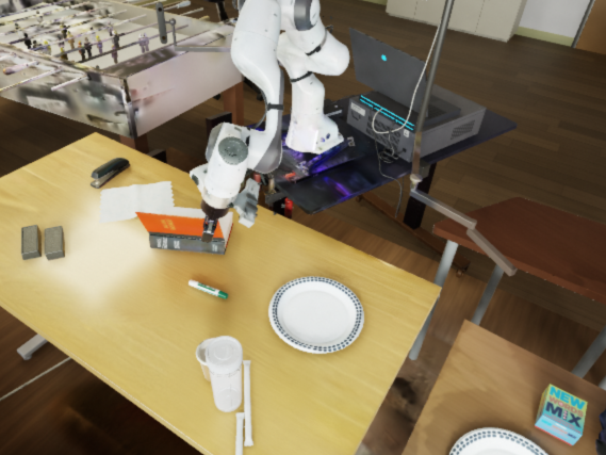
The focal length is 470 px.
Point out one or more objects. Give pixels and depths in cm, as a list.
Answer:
- wrapped straw [246, 379]: 114.6 cm
- white plate [315, 312]: 132.3 cm
- clear container [229, 392]: 102.9 cm
- white tissue [111, 208]: 160.9 cm

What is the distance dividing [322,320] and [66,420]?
1178mm

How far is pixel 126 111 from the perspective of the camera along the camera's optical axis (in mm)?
2343

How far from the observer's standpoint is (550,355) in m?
2.172

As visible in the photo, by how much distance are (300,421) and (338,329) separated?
0.278 meters

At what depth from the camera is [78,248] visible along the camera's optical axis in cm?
145.6

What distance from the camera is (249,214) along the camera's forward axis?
1185 mm

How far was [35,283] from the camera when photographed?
1339 mm

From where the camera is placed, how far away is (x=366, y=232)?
2.758m

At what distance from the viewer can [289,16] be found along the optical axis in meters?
1.176

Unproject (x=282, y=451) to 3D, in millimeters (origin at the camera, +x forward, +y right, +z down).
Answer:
(1031, -44, 485)

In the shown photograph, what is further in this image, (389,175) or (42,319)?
(389,175)

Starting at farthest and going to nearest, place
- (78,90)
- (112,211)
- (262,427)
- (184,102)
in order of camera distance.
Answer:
(184,102) → (78,90) → (112,211) → (262,427)

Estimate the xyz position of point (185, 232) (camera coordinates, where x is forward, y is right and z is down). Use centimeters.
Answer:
(141.3, -35.2, 1.6)

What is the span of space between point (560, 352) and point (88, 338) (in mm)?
2017

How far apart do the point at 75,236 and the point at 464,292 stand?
1851 mm

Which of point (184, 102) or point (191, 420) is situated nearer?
point (191, 420)

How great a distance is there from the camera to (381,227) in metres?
2.804
